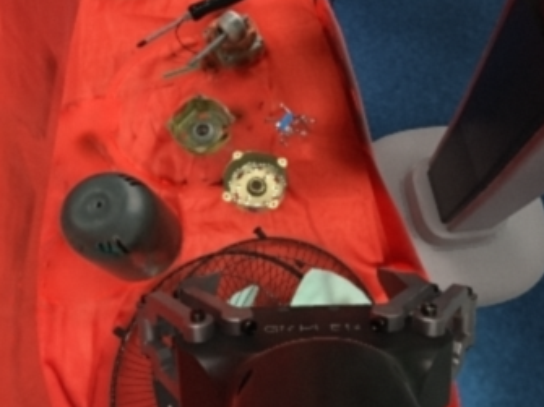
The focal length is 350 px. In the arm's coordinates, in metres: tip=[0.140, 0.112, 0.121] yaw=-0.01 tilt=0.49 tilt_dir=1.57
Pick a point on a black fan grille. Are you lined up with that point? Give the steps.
Black fan grille: at (168, 399)
Spot straight below the gripper: (293, 295)
Error right in the picture: about -0.121 m
Error up in the picture: about -0.095 m
Picture right, in the arm's axes = (cos(yaw), sin(yaw)) = (cos(-0.01), sin(-0.01)) = (1.000, -0.010)
Picture up, in the arm's axes = (-sin(yaw), cos(yaw)) = (0.010, 1.000)
Move = error right * picture right + error up * picture up = -0.121 * (1.000, -0.010) + (-0.095) * (0.010, 1.000) = (-0.122, -0.094) m
Goal = tip + move = (0.140, 0.112) + (-0.122, -0.094) = (0.018, 0.018) m
Length of the move = sqrt((-0.122)^2 + (-0.094)^2) = 0.154 m
Lined up (within 0.02 m)? 0.154 >= 0.02, so no
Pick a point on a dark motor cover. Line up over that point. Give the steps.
Dark motor cover: at (124, 239)
Spot straight below the gripper: (293, 295)
Error right in the picture: about -0.166 m
Error up in the picture: about 0.053 m
Picture right, in the arm's axes = (cos(yaw), sin(yaw)) = (cos(-0.01), sin(-0.01)) = (1.000, -0.010)
Picture up, in the arm's axes = (-sin(yaw), cos(yaw)) = (0.010, 1.000)
Move = error right * picture right + error up * picture up = -0.166 * (1.000, -0.010) + 0.053 * (0.010, 1.000) = (-0.165, 0.055) m
Goal = tip + move = (0.140, 0.112) + (-0.165, 0.055) = (-0.025, 0.167) m
Length of the move = sqrt((-0.165)^2 + 0.055^2) = 0.174 m
Already lined up (within 0.02 m)? 0.174 >= 0.02, so no
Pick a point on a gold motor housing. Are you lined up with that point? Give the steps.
Gold motor housing: at (184, 122)
Spot straight below the gripper: (293, 295)
Error right in the picture: about -0.148 m
Error up in the picture: about 0.257 m
Picture right, in the arm's axes = (cos(yaw), sin(yaw)) = (cos(-0.01), sin(-0.01)) = (1.000, -0.010)
Picture up, in the arm's axes = (-sin(yaw), cos(yaw)) = (0.010, 1.000)
Move = error right * picture right + error up * picture up = -0.148 * (1.000, -0.010) + 0.257 * (0.010, 1.000) = (-0.145, 0.258) m
Goal = tip + move = (0.140, 0.112) + (-0.145, 0.258) = (-0.005, 0.370) m
Length of the move = sqrt((-0.145)^2 + 0.258^2) = 0.296 m
Lined up (within 0.02 m)? 0.296 >= 0.02, so no
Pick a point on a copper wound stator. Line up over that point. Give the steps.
Copper wound stator: at (244, 47)
Spot straight below the gripper: (293, 295)
Error right in the picture: about -0.057 m
Error up in the picture: about 0.353 m
Picture right, in the arm's axes = (cos(yaw), sin(yaw)) = (cos(-0.01), sin(-0.01)) = (1.000, -0.010)
Picture up, in the arm's axes = (-sin(yaw), cos(yaw)) = (0.010, 1.000)
Move = error right * picture right + error up * picture up = -0.057 * (1.000, -0.010) + 0.353 * (0.010, 1.000) = (-0.053, 0.354) m
Goal = tip + move = (0.140, 0.112) + (-0.053, 0.354) = (0.087, 0.466) m
Length of the move = sqrt((-0.053)^2 + 0.354^2) = 0.358 m
Already lined up (within 0.02 m)? 0.358 >= 0.02, so no
